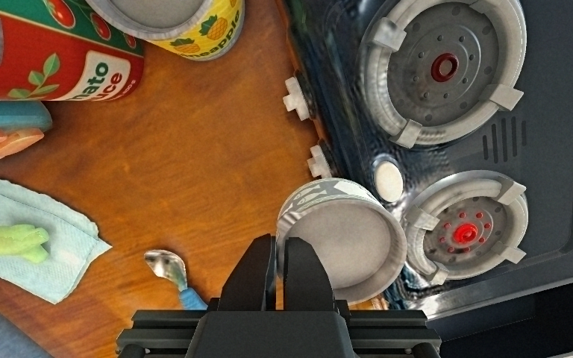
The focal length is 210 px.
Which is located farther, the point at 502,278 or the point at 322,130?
the point at 502,278

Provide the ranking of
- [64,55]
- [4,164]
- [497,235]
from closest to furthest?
[64,55]
[497,235]
[4,164]

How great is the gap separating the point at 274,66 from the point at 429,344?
0.165 metres

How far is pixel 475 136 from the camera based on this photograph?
0.128 meters

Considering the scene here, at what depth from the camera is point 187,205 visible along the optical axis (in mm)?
188

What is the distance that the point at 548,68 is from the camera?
116mm

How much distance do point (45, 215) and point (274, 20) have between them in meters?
0.251

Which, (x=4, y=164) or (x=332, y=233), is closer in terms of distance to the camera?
(x=332, y=233)

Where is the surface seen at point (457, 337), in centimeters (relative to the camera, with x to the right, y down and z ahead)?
(18.8, 17.4, 23.1)

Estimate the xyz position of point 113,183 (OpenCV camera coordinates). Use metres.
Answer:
(-0.149, 0.004, 0.180)

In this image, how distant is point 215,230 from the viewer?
197 mm

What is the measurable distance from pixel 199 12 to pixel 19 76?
78 millimetres

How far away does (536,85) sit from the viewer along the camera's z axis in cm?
11.8

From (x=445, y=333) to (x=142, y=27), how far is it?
364mm

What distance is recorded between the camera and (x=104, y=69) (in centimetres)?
12.0

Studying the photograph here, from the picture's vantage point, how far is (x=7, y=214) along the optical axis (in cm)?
18.5

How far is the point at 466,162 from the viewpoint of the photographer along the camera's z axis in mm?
134
